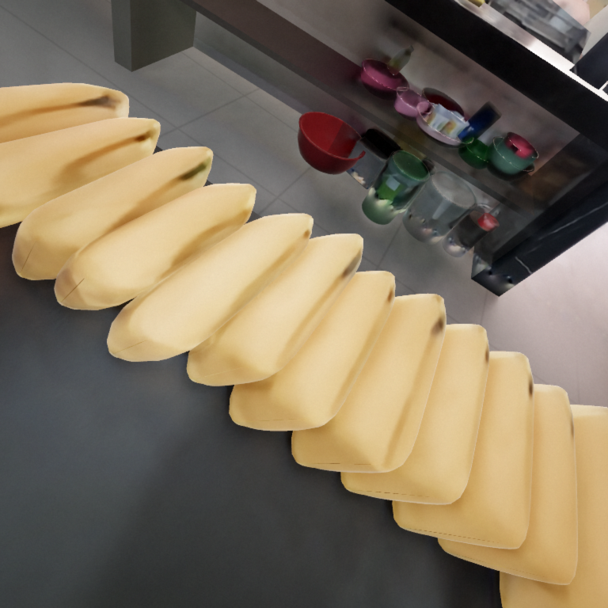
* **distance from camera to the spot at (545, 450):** 18.0 centimetres
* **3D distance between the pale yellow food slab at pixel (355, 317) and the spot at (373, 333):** 1.2 centimetres
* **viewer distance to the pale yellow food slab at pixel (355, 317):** 17.9 centimetres
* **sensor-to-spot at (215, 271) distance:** 16.1 centimetres
